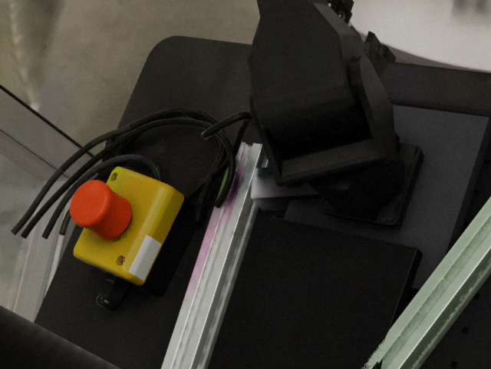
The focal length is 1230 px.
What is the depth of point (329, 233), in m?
0.917
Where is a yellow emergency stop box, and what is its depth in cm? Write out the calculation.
Position in the image: (115, 213)
Endpoints: (75, 192), (126, 227)
Size in pixels = √((126 - 75)² + (227 - 192)²) = 62 px
Real size ≈ 4.9 cm
Distance from the camera = focal length × real size / size in pixels = 1230 × 4.9 / 62 = 97.2 cm
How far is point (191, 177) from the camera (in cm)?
104.5
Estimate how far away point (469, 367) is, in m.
0.853
